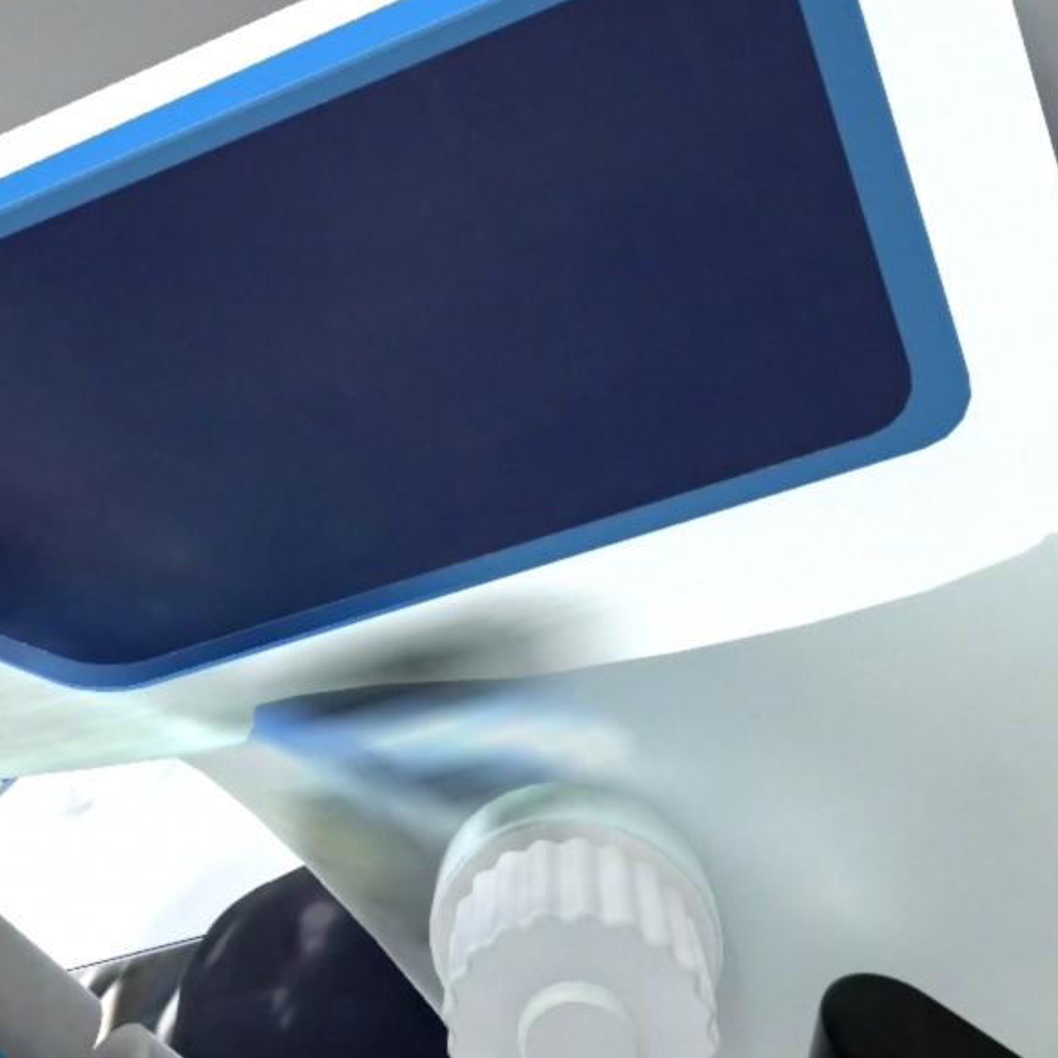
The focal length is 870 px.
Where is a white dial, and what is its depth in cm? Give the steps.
Pixel: (553, 888)
Opposite edges: (435, 964), (722, 964)
Size in pixels = 722 - 435 = 287 px
Physical size ≈ 3.7 cm
Depth = focal length * physical size / size in pixels = 870 * 3.7 / 287 = 11.2 cm
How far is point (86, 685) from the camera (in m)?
0.120
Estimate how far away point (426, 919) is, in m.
0.125
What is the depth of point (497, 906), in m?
0.103
